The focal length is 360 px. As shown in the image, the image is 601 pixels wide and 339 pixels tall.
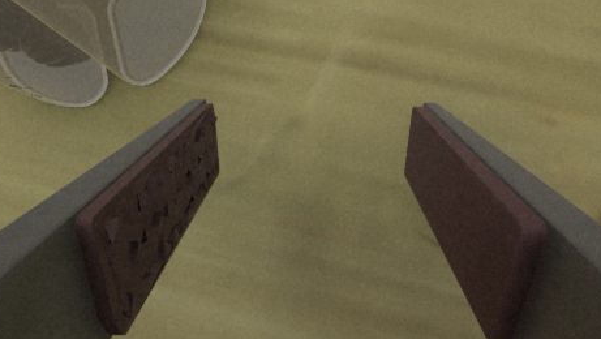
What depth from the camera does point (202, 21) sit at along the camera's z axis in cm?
19.2

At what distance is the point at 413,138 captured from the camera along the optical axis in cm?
8.8

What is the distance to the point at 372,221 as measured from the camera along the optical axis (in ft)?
0.519

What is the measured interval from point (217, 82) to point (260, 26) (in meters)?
0.037

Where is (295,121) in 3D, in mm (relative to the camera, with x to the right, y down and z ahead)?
(-2, -23, 173)

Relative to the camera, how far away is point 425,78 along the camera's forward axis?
16.9 centimetres

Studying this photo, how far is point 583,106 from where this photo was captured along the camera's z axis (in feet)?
0.516

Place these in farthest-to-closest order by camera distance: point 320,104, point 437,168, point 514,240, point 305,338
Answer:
1. point 320,104
2. point 305,338
3. point 437,168
4. point 514,240

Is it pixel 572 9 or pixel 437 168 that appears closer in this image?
pixel 437 168

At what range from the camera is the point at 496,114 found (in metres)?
0.162

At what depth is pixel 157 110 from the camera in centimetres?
18.3

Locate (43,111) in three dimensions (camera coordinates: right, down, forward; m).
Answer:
(-0.132, -0.030, 0.191)

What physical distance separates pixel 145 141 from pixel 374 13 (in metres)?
0.151

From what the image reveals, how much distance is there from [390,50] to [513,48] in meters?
0.057

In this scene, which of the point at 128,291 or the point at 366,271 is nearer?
the point at 128,291

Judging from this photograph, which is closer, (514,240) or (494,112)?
(514,240)

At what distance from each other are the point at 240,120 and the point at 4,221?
0.404 ft

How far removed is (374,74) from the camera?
173 mm

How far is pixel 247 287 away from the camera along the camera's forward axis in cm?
15.9

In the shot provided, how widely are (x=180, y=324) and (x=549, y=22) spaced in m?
0.219

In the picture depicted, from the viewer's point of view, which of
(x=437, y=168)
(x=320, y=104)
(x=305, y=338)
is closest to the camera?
(x=437, y=168)

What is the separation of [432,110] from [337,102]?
0.091 metres

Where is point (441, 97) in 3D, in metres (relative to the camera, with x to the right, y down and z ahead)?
(0.066, -0.034, 0.166)
